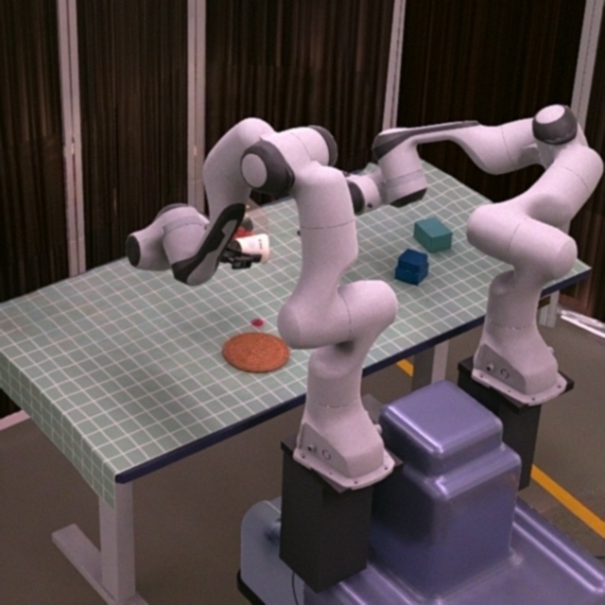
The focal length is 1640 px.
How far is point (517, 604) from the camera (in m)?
3.628
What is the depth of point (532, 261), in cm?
348.6
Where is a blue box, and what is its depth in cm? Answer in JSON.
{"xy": [410, 263], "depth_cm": 399.2}
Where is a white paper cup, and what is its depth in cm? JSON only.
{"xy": [250, 247], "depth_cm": 374.8}
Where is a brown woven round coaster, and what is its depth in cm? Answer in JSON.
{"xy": [245, 346], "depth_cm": 377.3}
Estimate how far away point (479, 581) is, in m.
3.669
